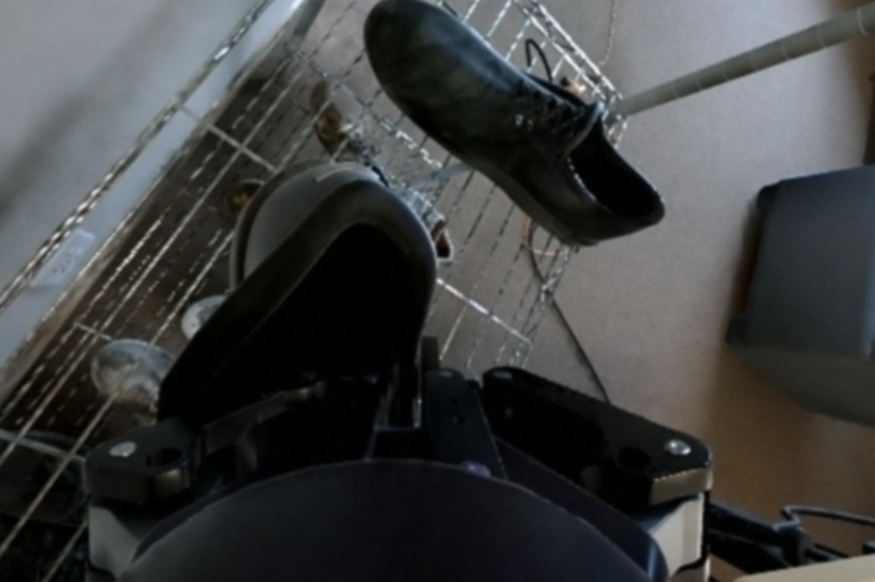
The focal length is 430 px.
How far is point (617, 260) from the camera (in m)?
1.410
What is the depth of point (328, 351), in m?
0.174
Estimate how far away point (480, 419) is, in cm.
9.5
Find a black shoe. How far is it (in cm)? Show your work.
Location: (492, 123)
Edge pixels: (376, 4), (652, 225)
Apparent size = √((652 - 376)² + (225 - 4)²) = 354 px
Physical size ≈ 30.9 cm
Distance from the camera = focal length · physical size / apparent size = 430 · 30.9 / 354 = 37.5 cm
